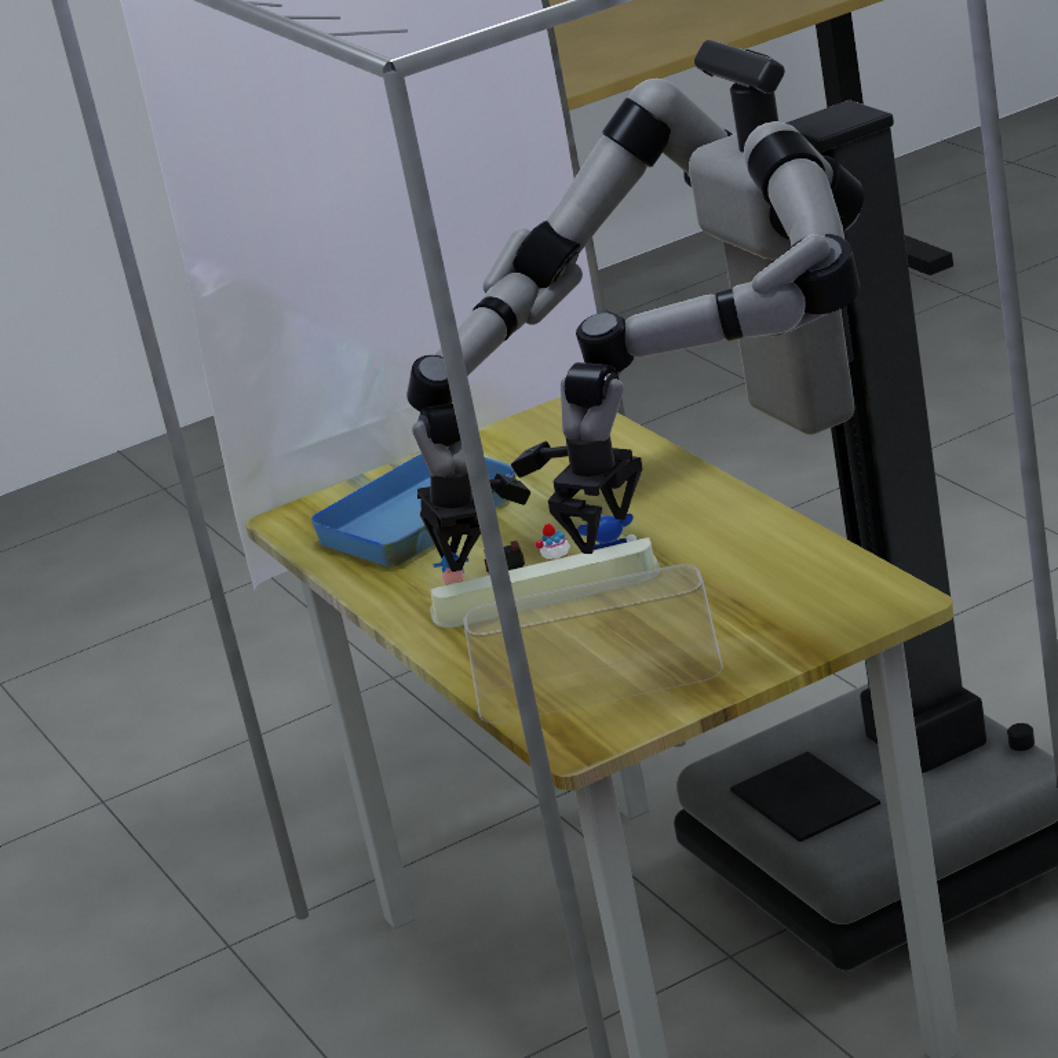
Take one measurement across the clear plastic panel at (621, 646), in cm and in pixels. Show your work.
Physical size ~ 15.2 cm
Edges: (607, 578), (631, 695)
Size in pixels = sqrt((631 - 607)**2 + (695 - 578)**2) = 119 px
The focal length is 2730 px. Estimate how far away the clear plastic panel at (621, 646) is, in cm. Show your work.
Distance from the camera = focal length * physical size / size in pixels = 2730 * 15.2 / 119 = 348.7 cm
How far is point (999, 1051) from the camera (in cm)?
387.2
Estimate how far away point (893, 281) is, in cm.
389.4
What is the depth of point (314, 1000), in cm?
428.9
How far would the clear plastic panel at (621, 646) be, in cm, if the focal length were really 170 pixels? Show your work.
Distance from the camera = focal length * physical size / size in pixels = 170 * 15.2 / 119 = 21.7 cm
